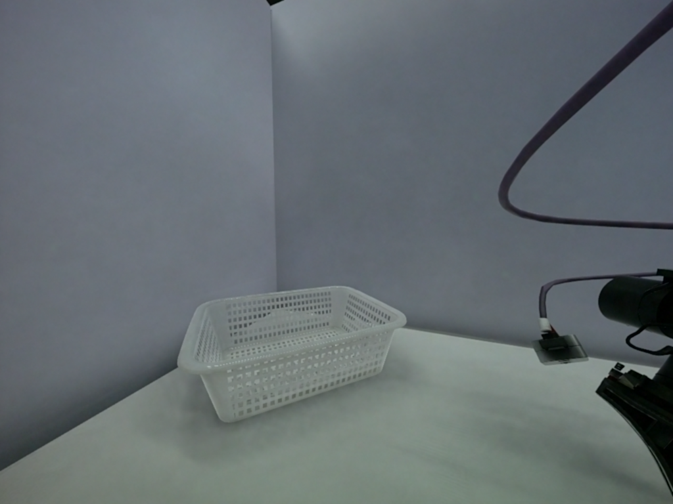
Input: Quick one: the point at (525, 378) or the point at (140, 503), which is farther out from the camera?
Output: The point at (525, 378)
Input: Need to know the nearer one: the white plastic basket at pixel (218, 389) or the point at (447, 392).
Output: The white plastic basket at pixel (218, 389)
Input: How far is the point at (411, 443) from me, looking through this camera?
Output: Roughly 28.0cm
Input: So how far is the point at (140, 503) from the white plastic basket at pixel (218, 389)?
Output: Roughly 10.4cm
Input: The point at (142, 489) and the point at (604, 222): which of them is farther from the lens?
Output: The point at (142, 489)
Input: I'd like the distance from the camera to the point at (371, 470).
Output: Roughly 24.9cm
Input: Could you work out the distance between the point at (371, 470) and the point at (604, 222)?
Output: Roughly 33.4cm
